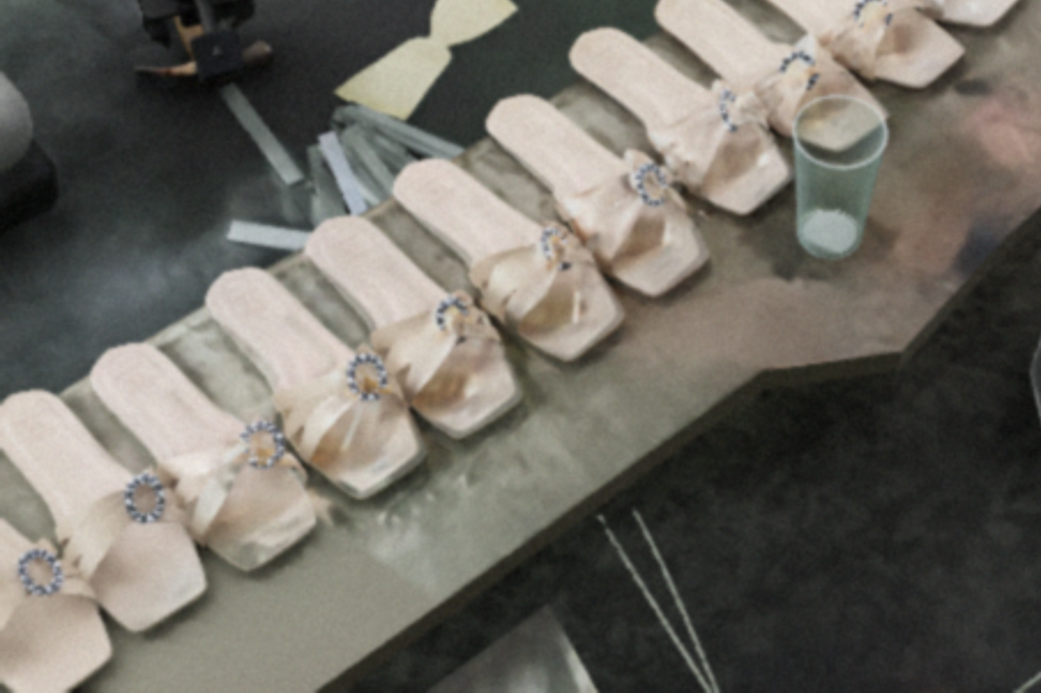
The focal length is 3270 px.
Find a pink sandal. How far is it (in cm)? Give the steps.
Location: (146, 553)
Opposite edges: (55, 527), (153, 470)
Size in pixels = √((153 - 55)² + (527 - 470)²) = 113 px
Physical size ≈ 8.7 cm
Depth = focal length × physical size / size in pixels = 3270 × 8.7 / 113 = 251.8 cm
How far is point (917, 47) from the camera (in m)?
2.957
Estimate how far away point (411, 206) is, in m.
2.804
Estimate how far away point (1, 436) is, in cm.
262.7
